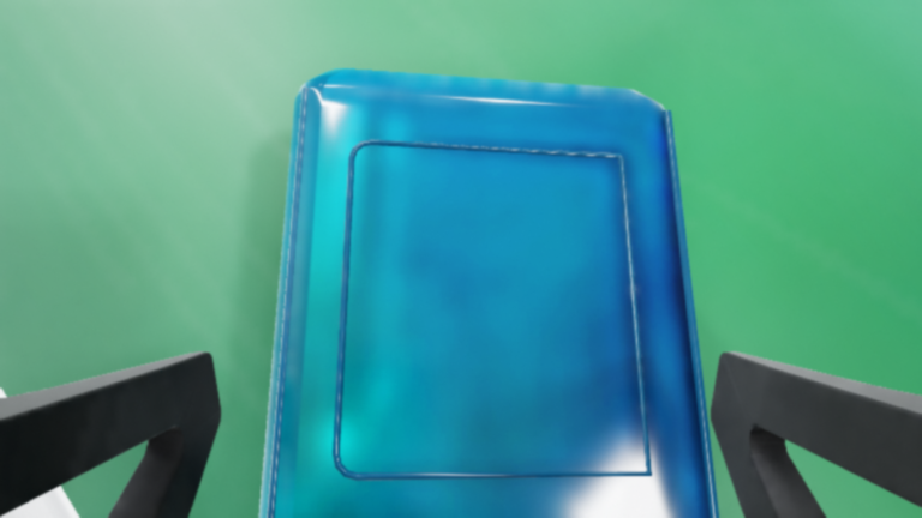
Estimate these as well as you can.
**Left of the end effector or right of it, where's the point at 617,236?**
Right

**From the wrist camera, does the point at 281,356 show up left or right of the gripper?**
Left

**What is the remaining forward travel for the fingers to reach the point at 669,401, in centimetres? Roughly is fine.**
1cm

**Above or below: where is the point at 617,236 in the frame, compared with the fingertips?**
Above

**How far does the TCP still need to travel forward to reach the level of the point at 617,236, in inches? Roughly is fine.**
1in

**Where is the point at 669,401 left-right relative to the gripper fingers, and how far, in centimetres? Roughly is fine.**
Right 4cm

